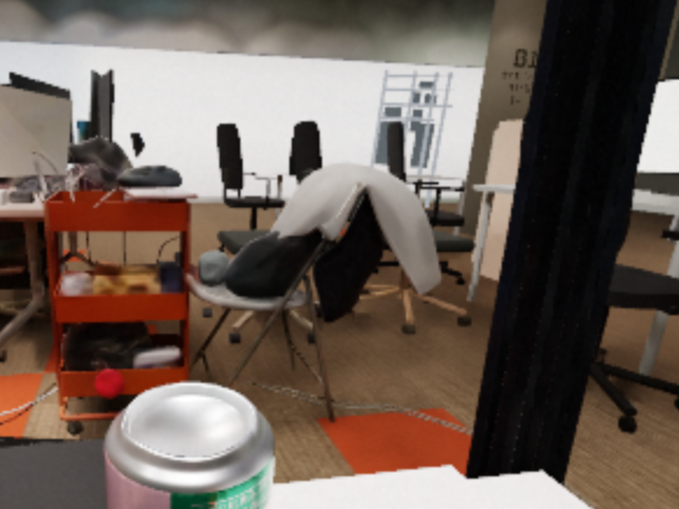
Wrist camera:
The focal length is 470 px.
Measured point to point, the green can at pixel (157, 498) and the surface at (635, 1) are 375 millimeters apart.
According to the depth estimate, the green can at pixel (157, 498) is 109 millimeters from the camera.
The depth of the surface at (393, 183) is 1738 millimeters.
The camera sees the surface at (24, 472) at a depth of 256 millimeters.
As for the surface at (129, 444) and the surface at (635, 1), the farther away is the surface at (635, 1).
